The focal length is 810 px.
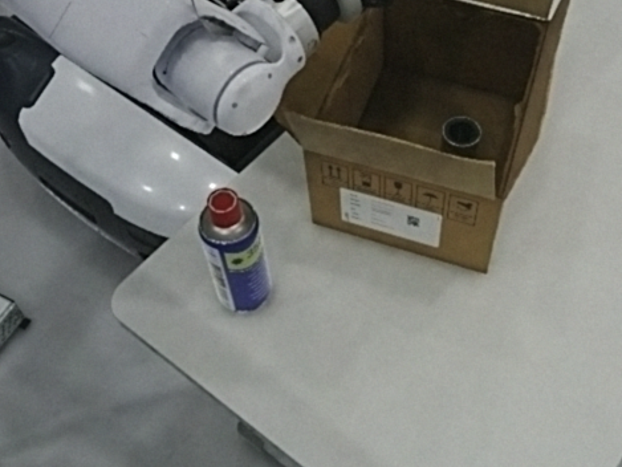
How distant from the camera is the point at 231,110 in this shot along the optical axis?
2.355 ft

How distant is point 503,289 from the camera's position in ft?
3.29

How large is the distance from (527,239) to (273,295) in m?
0.33

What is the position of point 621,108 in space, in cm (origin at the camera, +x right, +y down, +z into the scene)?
(45.7, -18.4, 115.0)

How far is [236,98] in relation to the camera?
2.338ft

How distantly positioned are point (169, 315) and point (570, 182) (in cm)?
55.5

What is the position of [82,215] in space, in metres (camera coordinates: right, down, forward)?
(-0.428, -0.037, 1.603)

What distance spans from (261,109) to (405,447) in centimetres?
41.4

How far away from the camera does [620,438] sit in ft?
2.94

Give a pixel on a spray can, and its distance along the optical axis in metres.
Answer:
(243, 242), 0.882 metres

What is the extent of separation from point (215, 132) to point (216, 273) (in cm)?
70.4

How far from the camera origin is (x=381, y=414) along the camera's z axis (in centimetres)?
93.1

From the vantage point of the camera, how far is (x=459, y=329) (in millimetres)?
979

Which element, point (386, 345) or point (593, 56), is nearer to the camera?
point (386, 345)

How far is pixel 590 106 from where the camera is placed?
1154 millimetres

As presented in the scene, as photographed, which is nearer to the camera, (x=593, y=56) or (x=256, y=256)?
(x=256, y=256)

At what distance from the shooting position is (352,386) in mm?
951

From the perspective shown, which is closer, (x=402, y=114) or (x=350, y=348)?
(x=350, y=348)
